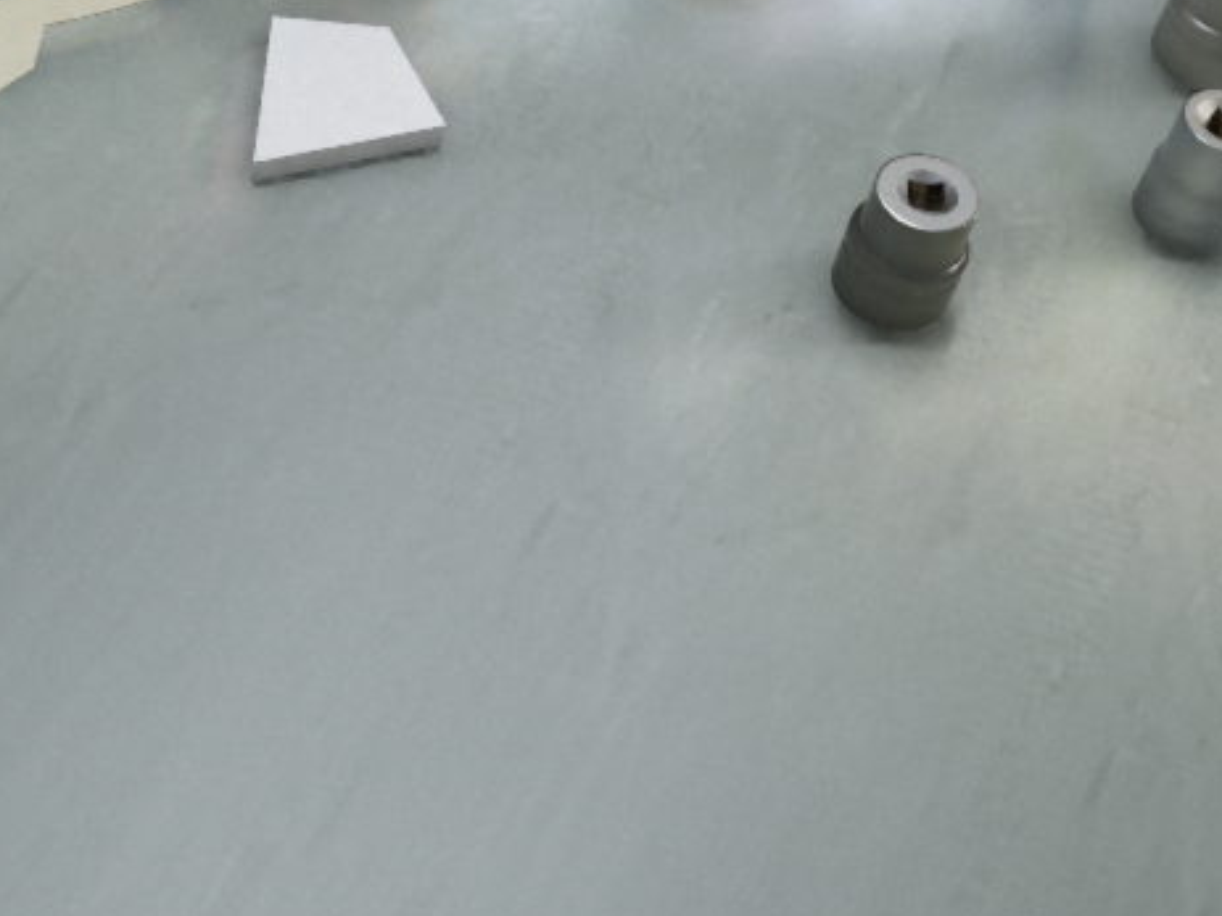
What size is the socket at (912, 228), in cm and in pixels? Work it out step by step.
True size ≈ 5.7 cm
Opposite edges: (872, 324), (943, 158)
Apparent size = sqrt((943 - 872)^2 + (324 - 158)^2) = 181 px
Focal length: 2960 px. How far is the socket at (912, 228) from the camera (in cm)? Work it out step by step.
Distance = focal length * true size / apparent size = 2960 * 5.7 / 181 = 93.2 cm
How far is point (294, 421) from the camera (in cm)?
91.7
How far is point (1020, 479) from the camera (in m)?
0.940
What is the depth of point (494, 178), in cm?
98.9
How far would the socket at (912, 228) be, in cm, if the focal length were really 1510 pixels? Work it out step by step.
Distance = focal length * true size / apparent size = 1510 * 5.7 / 181 = 47.6 cm
